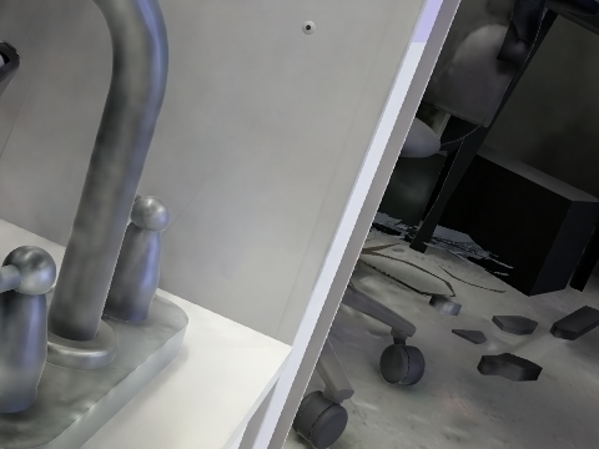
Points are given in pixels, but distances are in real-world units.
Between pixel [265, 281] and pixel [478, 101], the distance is 42.1 in.
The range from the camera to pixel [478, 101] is 56.6 in.
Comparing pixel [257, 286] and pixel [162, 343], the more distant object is pixel [257, 286].
